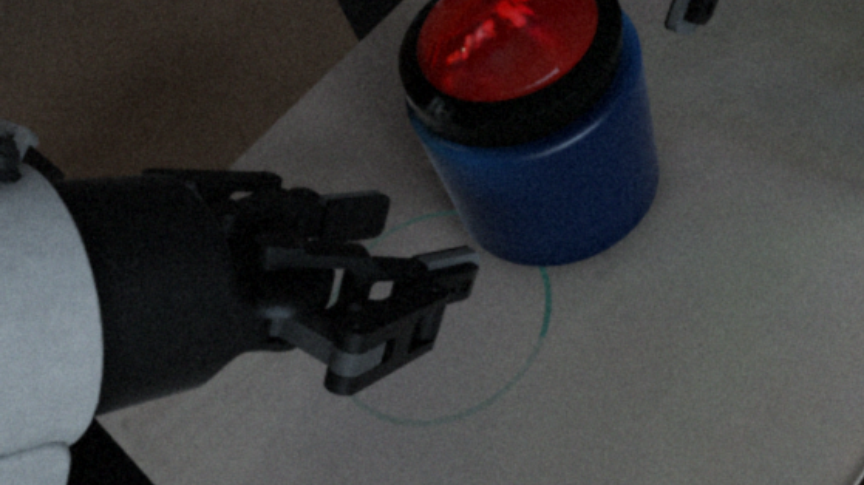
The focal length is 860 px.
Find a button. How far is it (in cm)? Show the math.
Pixel: (577, 113)
Endpoints: (432, 164), (642, 59)
Size in the image = √((642 - 432)² + (164 - 59)²) = 235 px
Real size ≈ 10.1 cm
Distance from the camera = focal length · real size / size in the image = 860 · 10.1 / 235 = 37.0 cm
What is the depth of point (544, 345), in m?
0.401
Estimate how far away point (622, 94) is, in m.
0.356
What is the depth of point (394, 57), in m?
0.535
